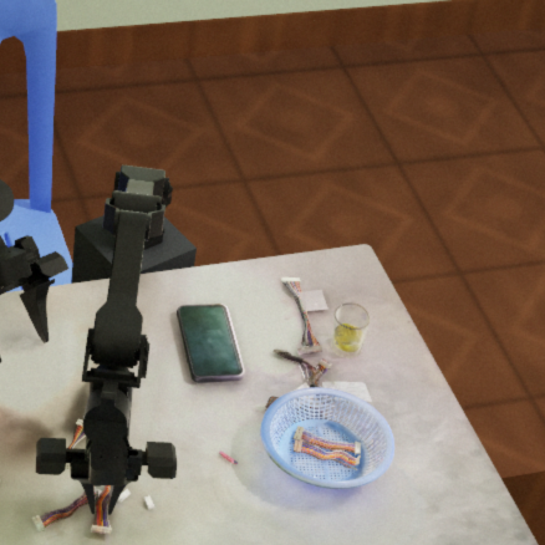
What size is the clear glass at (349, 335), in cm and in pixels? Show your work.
True size ≈ 8.3 cm
Opposite edges: (348, 358), (352, 303)
Size in the image = √((352 - 348)² + (358 - 303)²) = 55 px
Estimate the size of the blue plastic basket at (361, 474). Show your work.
True size ≈ 19.3 cm
Opposite edges: (262, 421), (394, 454)
Size in the image = √((394 - 262)² + (454 - 421)²) = 136 px
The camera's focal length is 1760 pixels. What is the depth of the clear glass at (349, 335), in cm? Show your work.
Depth = focal length × true size / size in the image = 1760 × 8.3 / 55 = 265.6 cm
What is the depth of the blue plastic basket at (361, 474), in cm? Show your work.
Depth = focal length × true size / size in the image = 1760 × 19.3 / 136 = 249.8 cm
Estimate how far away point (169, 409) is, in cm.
256.1
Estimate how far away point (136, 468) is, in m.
2.29
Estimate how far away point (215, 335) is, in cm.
266.7
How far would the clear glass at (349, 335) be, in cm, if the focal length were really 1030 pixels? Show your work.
Depth = focal length × true size / size in the image = 1030 × 8.3 / 55 = 155.4 cm
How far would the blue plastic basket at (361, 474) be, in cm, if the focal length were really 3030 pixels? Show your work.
Depth = focal length × true size / size in the image = 3030 × 19.3 / 136 = 430.0 cm
